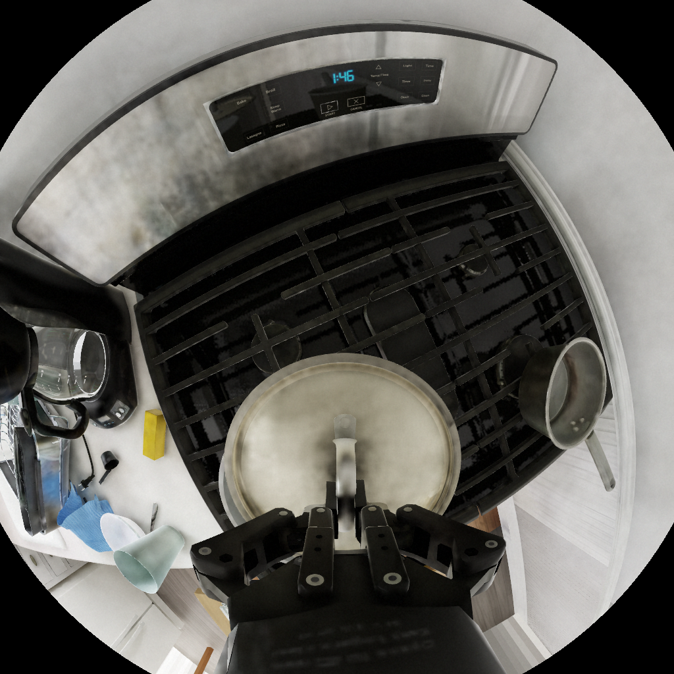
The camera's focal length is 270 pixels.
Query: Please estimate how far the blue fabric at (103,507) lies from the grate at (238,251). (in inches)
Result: 23.5 in
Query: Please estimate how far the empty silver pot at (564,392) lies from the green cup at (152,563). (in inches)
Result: 27.5 in
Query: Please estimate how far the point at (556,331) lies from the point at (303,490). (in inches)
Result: 20.1 in
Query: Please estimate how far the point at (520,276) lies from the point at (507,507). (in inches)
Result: 55.6 in
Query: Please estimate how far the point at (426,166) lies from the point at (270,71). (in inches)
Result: 12.7 in
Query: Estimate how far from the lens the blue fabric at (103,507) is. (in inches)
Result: 12.5 in
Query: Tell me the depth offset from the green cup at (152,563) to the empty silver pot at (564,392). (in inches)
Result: 3.9 in
